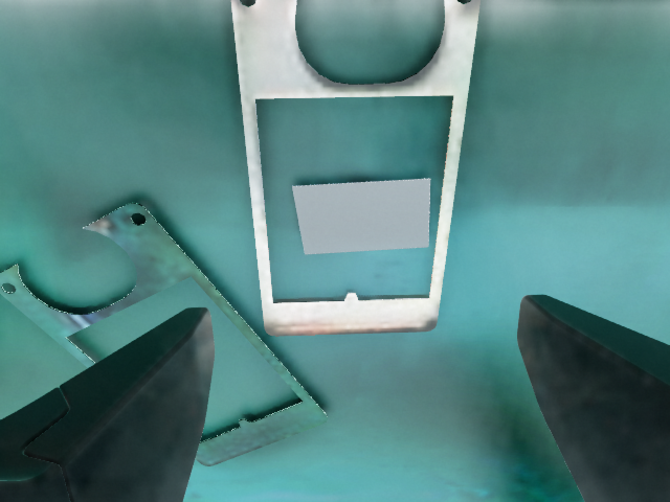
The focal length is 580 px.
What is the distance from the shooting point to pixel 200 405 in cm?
9.6

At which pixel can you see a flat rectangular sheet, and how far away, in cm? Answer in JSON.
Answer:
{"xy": [329, 226], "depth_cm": 14.5}

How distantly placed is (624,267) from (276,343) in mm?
101

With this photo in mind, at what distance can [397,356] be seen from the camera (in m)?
0.177

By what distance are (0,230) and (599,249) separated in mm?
156

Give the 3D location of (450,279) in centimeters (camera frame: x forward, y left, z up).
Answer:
(16.0, -3.2, -0.8)

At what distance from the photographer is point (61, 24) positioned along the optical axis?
117mm

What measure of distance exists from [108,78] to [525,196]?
0.101 m

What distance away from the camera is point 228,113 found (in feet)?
0.425

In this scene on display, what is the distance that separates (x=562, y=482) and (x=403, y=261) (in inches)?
5.00

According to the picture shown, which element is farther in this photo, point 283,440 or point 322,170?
point 283,440

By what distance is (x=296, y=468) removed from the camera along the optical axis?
8.20 inches

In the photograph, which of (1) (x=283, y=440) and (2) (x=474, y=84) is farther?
(1) (x=283, y=440)

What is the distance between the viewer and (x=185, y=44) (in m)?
0.120

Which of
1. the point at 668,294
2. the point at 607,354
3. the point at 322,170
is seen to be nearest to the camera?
the point at 607,354

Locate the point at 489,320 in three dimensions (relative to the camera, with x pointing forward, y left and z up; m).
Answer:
(0.169, -0.045, -0.020)

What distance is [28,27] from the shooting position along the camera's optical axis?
0.117 metres

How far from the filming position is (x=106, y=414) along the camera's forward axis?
0.215 ft
